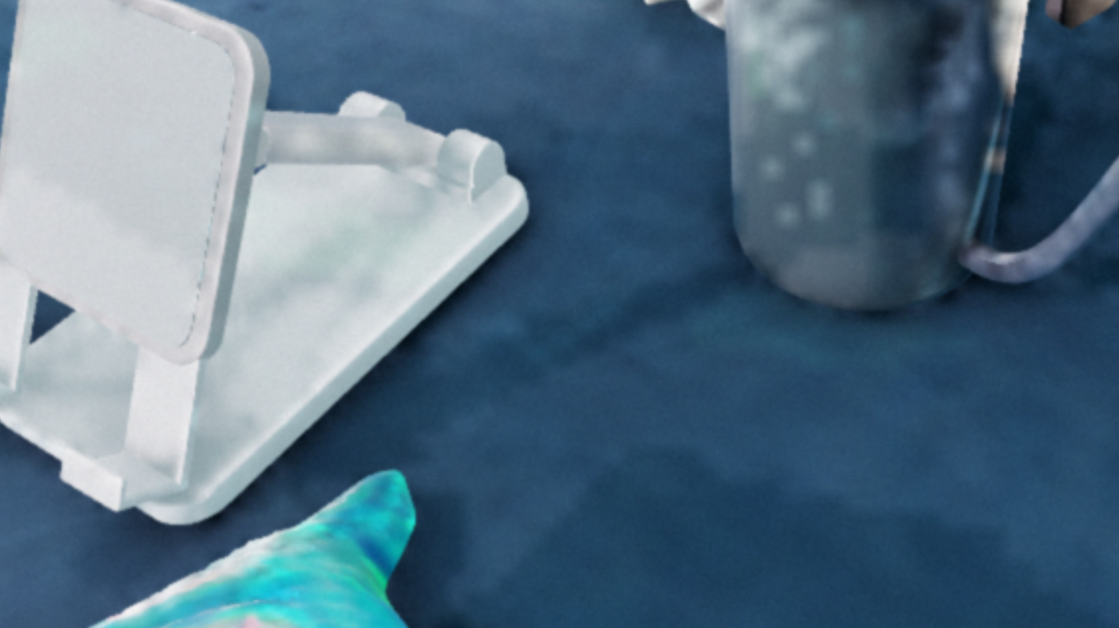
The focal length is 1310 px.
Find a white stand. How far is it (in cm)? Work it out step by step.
Pixel: (142, 233)
Endpoints: (95, 499), (268, 111)
Size in pixels = sqrt((268 - 95)**2 + (499 - 111)**2) = 425 px
Actual size ~ 8.5 cm
Depth = focal length * actual size / size in pixels = 1310 * 8.5 / 425 = 26.2 cm
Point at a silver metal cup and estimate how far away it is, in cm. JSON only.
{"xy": [877, 74], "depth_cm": 25.3}
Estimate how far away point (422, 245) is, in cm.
30.6
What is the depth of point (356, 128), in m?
0.298
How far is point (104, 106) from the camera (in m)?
0.246
